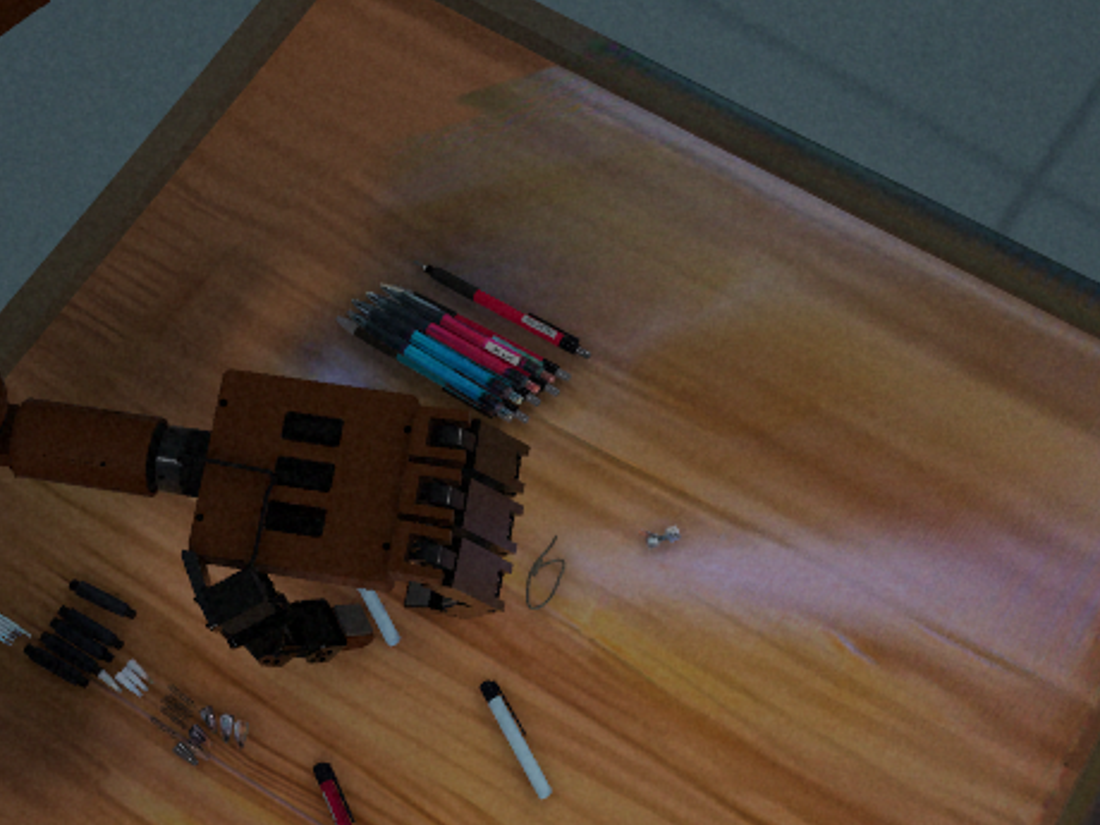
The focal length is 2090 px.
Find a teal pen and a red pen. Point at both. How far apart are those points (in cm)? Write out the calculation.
Teal pen: at (383, 319), depth ≈ 147.8 cm
Red pen: at (472, 292), depth ≈ 149.5 cm
Gap across the image ≈ 6.6 cm
Depth gap = 149.5 − 147.8 = 1.7 cm
Straight-line distance = √(gap across the image² + depth gap²) = √(6.6² + 1.7²) = 6.8 cm
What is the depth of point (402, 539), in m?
1.24
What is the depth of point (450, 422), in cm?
126.2
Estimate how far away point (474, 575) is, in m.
1.27
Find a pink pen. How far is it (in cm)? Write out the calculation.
Pixel: (405, 297)
Opposite edges: (400, 294), (554, 377)
Size in the image = √((554 − 400)² + (377 − 294)²) = 175 px
Actual size ≈ 12.5 cm
Depth = focal length × actual size ÷ size in the image = 2090 × 12.5 ÷ 175 = 149.3 cm
